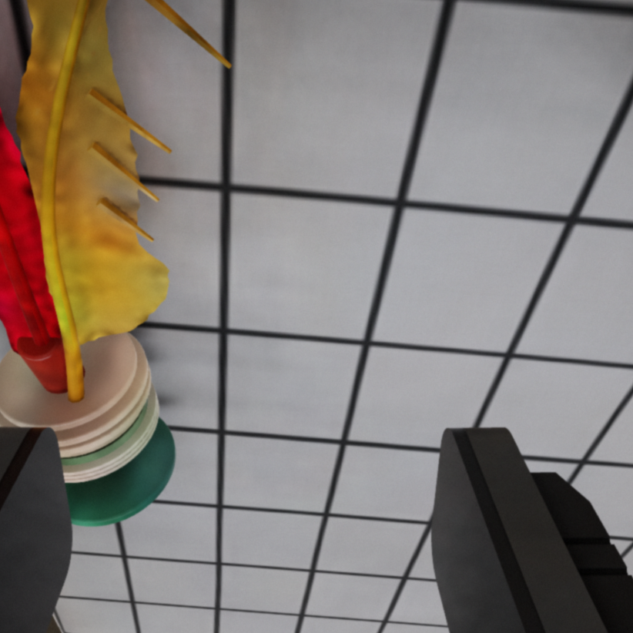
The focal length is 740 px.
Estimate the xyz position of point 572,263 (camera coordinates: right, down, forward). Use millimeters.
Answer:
(60, -12, 177)

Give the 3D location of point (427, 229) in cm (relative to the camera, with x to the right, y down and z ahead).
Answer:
(2.5, -2.0, 17.0)

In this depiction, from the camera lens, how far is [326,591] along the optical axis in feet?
1.047

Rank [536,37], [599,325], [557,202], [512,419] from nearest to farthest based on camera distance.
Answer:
[536,37]
[557,202]
[599,325]
[512,419]

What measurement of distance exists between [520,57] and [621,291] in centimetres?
7.1

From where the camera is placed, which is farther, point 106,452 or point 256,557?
point 256,557

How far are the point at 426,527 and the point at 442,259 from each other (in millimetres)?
133

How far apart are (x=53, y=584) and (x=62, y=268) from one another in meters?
0.069

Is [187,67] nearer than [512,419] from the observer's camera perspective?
Yes

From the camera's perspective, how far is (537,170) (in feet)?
0.517

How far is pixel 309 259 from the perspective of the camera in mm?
177

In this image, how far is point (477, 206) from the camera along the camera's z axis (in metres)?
0.165

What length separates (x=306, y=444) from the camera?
0.236m

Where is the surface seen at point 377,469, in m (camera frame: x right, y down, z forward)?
(0.020, 0.050, 0.246)

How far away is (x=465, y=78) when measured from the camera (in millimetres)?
142

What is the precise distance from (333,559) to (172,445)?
11.6 centimetres

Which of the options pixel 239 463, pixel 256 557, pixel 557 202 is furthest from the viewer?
pixel 256 557

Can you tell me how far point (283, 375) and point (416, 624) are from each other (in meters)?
0.191

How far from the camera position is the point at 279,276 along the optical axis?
181 mm

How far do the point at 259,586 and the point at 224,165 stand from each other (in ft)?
0.712

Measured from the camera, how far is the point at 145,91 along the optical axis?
14.5cm

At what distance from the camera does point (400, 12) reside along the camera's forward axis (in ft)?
0.436

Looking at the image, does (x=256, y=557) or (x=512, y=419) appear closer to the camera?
(x=512, y=419)
